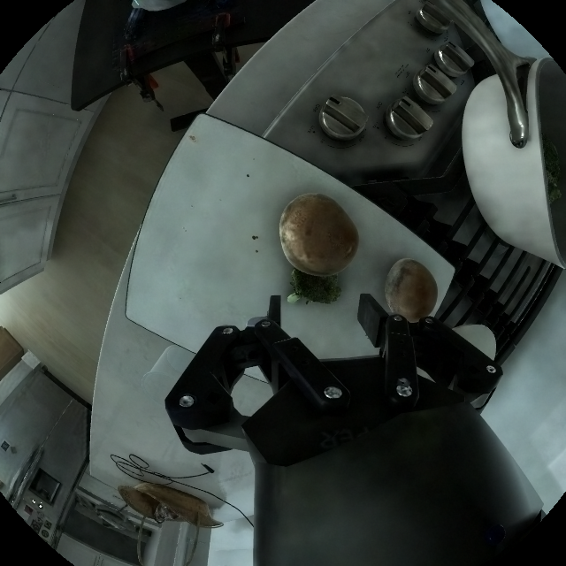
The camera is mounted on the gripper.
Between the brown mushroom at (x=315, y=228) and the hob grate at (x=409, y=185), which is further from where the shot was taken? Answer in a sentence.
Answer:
The hob grate is the farther one.
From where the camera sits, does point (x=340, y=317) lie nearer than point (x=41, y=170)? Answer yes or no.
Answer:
Yes.
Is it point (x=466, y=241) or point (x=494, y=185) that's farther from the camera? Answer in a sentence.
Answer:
It would be point (x=466, y=241).
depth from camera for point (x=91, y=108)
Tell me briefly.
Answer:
0.715 meters or so.
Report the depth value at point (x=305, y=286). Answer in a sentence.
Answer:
Point (x=305, y=286) sits about 0.194 meters away.
